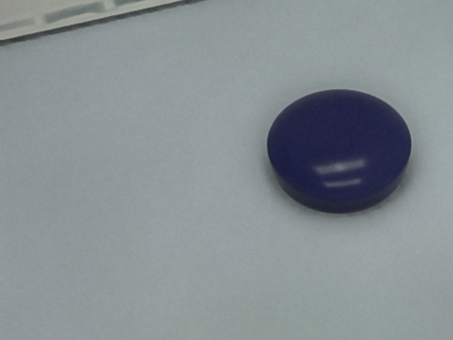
A gripper closing on the blue round magnet needs an opening of about 30 mm.
